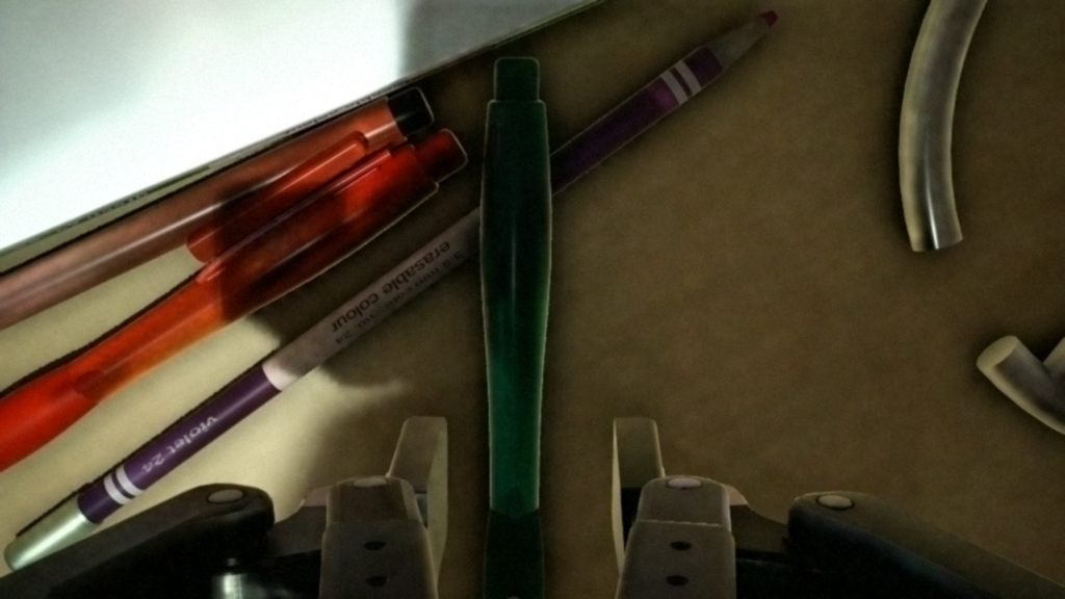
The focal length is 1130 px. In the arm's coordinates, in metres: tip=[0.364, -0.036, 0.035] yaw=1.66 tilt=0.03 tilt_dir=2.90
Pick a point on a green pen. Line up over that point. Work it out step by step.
Green pen: pixel (527, 154)
Spot straight below the gripper: (529, 449)
Gap right in the picture ≈ 0.000 m
Gap up in the picture ≈ 0.056 m
Picture right, in the arm's axes = (cos(yaw), sin(yaw)) = (cos(1.66), sin(1.66)) = (-0.089, 0.996)
Picture up, in the arm's axes = (-sin(yaw), cos(yaw)) = (-0.996, -0.089)
Move = gap right × picture right + gap up × picture up = 0.000 × (-0.089, 0.996) + 0.056 × (-0.996, -0.089) = (-0.056, -0.005) m
Target = tip + move = (0.364, -0.036) + (-0.056, -0.005) = (0.308, -0.041) m
Distance to move = √((-0.056)² + (-0.005)²) = 0.056 m
Lined up before the move (within 0.02 m)? 0.056 ≥ 0.02, so no
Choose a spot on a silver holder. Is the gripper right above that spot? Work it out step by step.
Silver holder: pixel (924, 83)
Spot straight below the gripper: (529, 449)
Gap right in the picture ≈ 0.073 m
Gap up in the picture ≈ 0.069 m
Picture right, in the arm's axes = (cos(yaw), sin(yaw)) = (cos(1.66), sin(1.66)) = (-0.089, 0.996)
Picture up, in the arm's axes = (-sin(yaw), cos(yaw)) = (-0.996, -0.089)
Move = gap right × picture right + gap up × picture up = 0.073 × (-0.089, 0.996) + 0.069 × (-0.996, -0.089) = (-0.075, 0.067) m
Target = tip + move = (0.364, -0.036) + (-0.075, 0.067) = (0.289, 0.031) m
Distance to move = √((-0.075)² + 0.067²) = 0.101 m
Lined up (within 0.02 m)? 0.101 ≥ 0.02, so no
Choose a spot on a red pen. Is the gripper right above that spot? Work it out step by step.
Red pen: pixel (43, 410)
Spot straight below the gripper: (529, 449)
Gap right in the picture ≈ -0.093 m
Gap up in the picture ≈ 0.007 m
Picture right, in the arm's axes = (cos(yaw), sin(yaw)) = (cos(1.66), sin(1.66)) = (-0.089, 0.996)
Picture up, in the arm's axes = (-sin(yaw), cos(yaw)) = (-0.996, -0.089)
Move = gap right × picture right + gap up × picture up = -0.093 × (-0.089, 0.996) + 0.007 × (-0.996, -0.089) = (0.001, -0.093) m
Target = tip + move = (0.364, -0.036) + (0.001, -0.093) = (0.365, -0.129) m
Distance to move = √(0.001² + (-0.093)²) = 0.093 m
Lined up (within 0.02 m)? 0.093 ≥ 0.02, so no
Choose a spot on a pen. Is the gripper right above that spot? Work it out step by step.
Pen: pixel (132, 235)
Spot straight below the gripper: (529, 449)
Gap right in the picture ≈ -0.075 m
Gap up in the picture ≈ 0.040 m
Picture right, in the arm's axes = (cos(yaw), sin(yaw)) = (cos(1.66), sin(1.66)) = (-0.089, 0.996)
Picture up, in the arm's axes = (-sin(yaw), cos(yaw)) = (-0.996, -0.089)
Move = gap right × picture right + gap up × picture up = -0.075 × (-0.089, 0.996) + 0.040 × (-0.996, -0.089) = (-0.033, -0.078) m
Target = tip + move = (0.364, -0.036) + (-0.033, -0.078) = (0.331, -0.114) m
Distance to move = √((-0.033)² + (-0.078)²) = 0.085 m
Lined up (within 0.02 m)? 0.085 ≥ 0.02, so no
